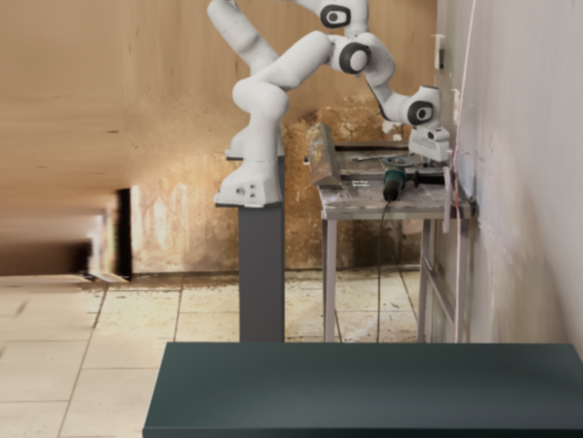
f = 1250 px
### Find the distance between the spot at pixel 120,81 and the camera. Tell me briefly.
18.9 ft, roughly.

### closer one? the spot at pixel 578,340 / the spot at pixel 354,187
Answer in a sentence.
The spot at pixel 578,340 is closest.

### Is the spot at pixel 185,303 in front of the spot at pixel 330,275, as seen from the camera? Yes or no?
No.

### Looking at this photo, what's the depth of the spot at pixel 341,188? Answer in a sentence.
It's 13.8 ft away.

### Estimate the camera's range to the spot at pixel 254,104. Answer in a sentence.
That's 12.8 ft.

